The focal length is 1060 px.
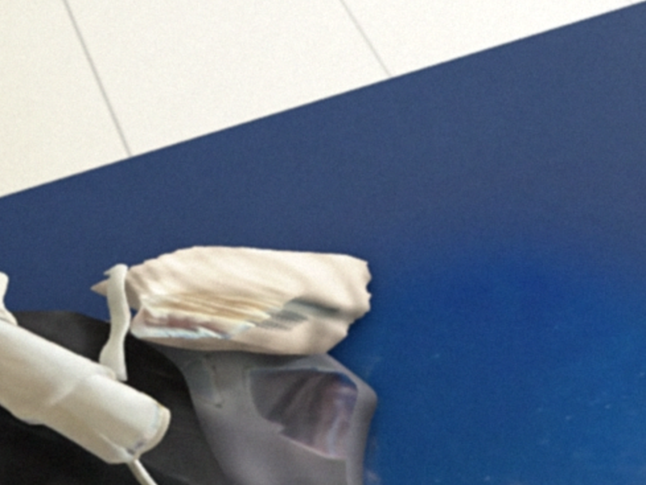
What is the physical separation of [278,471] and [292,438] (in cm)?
1.9

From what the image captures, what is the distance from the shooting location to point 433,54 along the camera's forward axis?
181.7 cm

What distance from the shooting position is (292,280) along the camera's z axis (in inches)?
21.50

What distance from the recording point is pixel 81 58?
5.881ft

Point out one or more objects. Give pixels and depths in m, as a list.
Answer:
- translucent grey plastic bag [292, 457]: 0.517 m

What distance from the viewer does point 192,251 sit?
1.862 ft

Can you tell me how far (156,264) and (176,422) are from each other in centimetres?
8.6

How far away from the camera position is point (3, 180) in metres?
1.630

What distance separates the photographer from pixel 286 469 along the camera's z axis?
514 mm

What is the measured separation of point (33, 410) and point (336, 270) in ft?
0.710

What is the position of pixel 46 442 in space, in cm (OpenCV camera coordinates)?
(-11.9, 8.6, 44.4)

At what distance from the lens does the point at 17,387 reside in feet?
1.385

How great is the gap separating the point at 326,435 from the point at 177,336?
9.9 cm

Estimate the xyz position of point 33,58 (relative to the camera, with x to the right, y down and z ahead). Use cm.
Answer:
(-49.4, -31.3, 179.0)

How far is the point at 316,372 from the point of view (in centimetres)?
55.7
